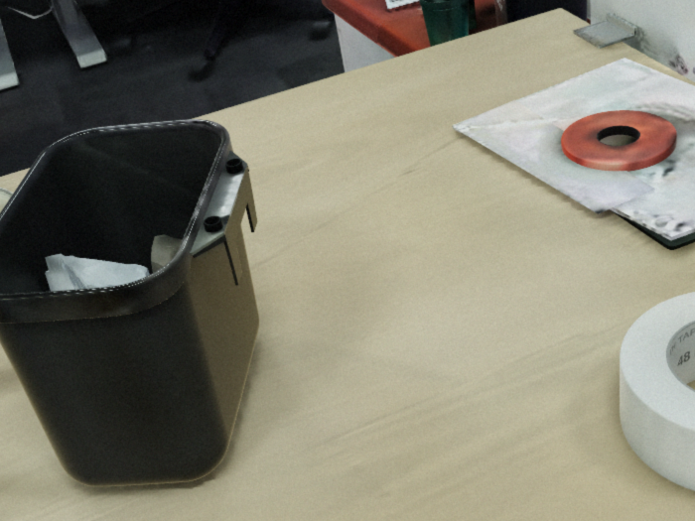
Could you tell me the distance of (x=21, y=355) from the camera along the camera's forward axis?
1.908ft

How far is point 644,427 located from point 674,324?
7.6cm

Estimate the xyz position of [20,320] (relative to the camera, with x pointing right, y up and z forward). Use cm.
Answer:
(-17.2, -3.2, 55.7)

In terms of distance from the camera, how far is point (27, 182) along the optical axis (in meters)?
0.66

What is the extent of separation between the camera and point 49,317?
55.4 cm

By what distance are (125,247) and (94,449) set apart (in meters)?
0.18

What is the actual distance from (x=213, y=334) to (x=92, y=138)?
0.571 ft

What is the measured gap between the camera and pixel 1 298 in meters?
0.55

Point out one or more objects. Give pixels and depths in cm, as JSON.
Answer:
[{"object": "red ring", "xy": [588, 137], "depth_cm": 90.0}, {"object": "black landfill bin", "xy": [159, 371], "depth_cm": 58.1}]

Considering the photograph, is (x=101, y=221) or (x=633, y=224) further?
(x=633, y=224)

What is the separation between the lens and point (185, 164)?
709 mm

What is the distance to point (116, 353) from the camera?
22.54 inches

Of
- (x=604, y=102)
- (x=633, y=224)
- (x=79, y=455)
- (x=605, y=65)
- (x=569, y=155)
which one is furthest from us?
(x=605, y=65)

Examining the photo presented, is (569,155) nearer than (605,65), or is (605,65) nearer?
(569,155)

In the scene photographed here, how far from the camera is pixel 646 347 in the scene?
0.61 metres

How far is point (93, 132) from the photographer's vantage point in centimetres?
70.3

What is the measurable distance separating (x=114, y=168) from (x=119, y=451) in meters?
0.20

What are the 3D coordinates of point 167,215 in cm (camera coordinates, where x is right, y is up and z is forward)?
(-12.5, 3.1, 73.3)
